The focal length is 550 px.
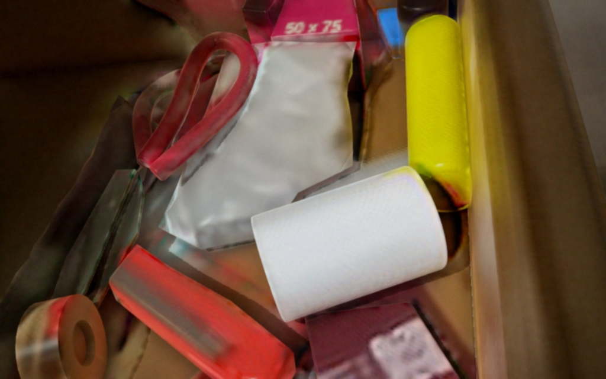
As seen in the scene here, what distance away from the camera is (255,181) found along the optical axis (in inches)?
9.03

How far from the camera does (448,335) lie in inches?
7.25

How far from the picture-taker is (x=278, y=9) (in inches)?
11.35

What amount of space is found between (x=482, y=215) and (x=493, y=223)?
31mm

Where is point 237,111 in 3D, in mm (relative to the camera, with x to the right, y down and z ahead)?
(-30, -35, 247)

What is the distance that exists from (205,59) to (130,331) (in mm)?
133

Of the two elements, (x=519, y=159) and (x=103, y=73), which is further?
(x=103, y=73)

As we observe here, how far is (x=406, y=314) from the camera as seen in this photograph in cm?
18.6

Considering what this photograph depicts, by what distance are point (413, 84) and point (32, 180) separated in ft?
0.65

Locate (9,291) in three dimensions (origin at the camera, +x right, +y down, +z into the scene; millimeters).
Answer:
(-111, 39, 208)

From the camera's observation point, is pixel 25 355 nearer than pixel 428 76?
Yes

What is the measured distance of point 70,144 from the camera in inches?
11.93

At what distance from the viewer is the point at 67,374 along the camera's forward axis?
17.4 centimetres

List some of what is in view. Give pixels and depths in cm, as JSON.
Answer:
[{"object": "red scissors", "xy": [150, 147], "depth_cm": 23.7}, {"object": "white paper roll", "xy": [383, 245], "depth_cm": 17.6}, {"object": "small blue block", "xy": [383, 15], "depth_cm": 30.1}]

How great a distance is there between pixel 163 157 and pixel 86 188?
0.134 feet

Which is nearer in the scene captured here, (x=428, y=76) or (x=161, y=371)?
(x=161, y=371)

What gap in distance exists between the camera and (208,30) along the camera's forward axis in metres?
0.33

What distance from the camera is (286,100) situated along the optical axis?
0.25m
